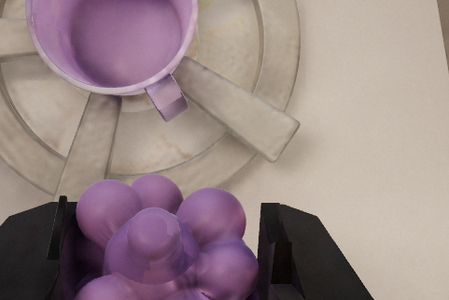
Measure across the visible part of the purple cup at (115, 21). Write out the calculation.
Actual span ≈ 5.1 cm
Endpoints: (25, 13), (195, 29)
Span in pixels = √((195 - 25)² + (29 - 13)²) = 171 px
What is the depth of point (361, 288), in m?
0.11
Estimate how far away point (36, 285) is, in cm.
11.2
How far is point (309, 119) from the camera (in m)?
0.26
